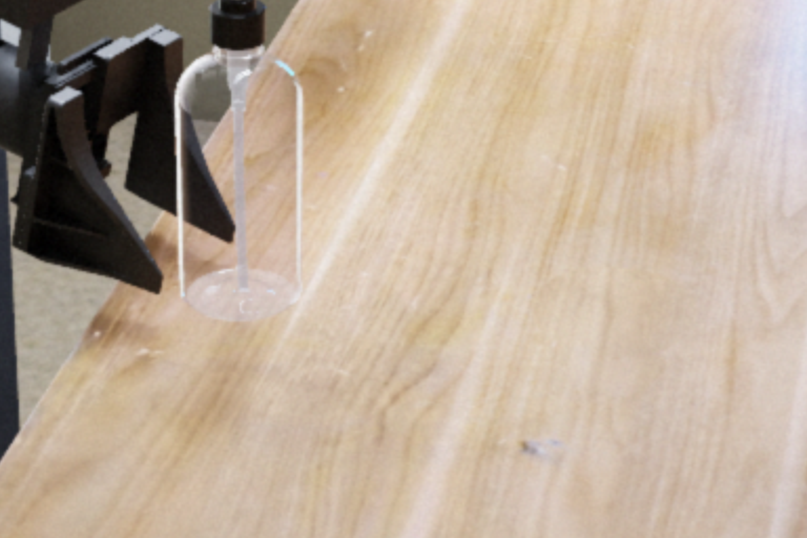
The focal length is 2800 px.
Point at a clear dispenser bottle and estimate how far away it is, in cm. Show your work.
Pixel: (234, 133)
Edges: (238, 50), (238, 321)
Apparent span = 321 − 50 = 271 px
Physical span ≈ 15.5 cm
Depth = focal length × physical span ÷ apparent span = 2800 × 15.5 ÷ 271 = 160.1 cm
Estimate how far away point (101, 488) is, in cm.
140.2
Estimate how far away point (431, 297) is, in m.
1.584
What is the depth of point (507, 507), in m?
1.389
